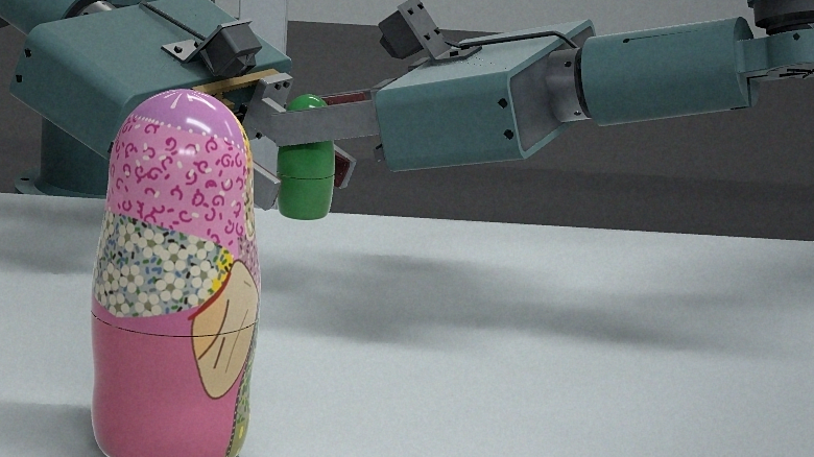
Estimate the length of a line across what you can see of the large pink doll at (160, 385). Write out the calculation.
True size ≈ 7.2 cm
Endpoints: (94, 383), (250, 388)
Size in the image = √((250 - 94)² + (388 - 383)²) = 156 px
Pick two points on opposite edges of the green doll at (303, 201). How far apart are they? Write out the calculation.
True size ≈ 2.4 cm
Endpoints: (302, 220), (305, 178)
Size in the image = √((305 - 302)² + (220 - 178)²) = 42 px
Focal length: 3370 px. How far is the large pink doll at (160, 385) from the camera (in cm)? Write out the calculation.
Distance = focal length × true size / size in the image = 3370 × 7.2 / 156 = 155.5 cm
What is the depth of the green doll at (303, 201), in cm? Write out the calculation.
Distance = focal length × true size / size in the image = 3370 × 2.4 / 42 = 192.6 cm
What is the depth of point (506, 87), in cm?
168.9
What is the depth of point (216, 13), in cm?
192.6
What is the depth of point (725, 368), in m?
1.749
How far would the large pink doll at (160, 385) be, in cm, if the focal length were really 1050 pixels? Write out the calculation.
Distance = focal length × true size / size in the image = 1050 × 7.2 / 156 = 48.5 cm
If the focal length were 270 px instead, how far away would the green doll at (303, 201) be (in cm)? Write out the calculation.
Distance = focal length × true size / size in the image = 270 × 2.4 / 42 = 15.4 cm
